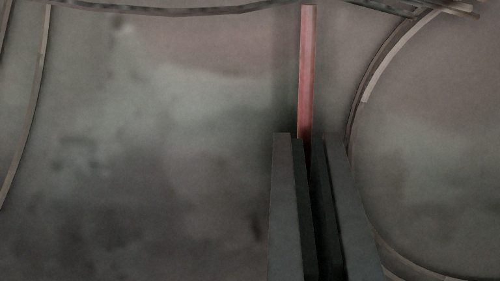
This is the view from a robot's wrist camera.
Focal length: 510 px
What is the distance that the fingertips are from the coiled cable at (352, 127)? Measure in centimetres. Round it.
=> about 2 centimetres
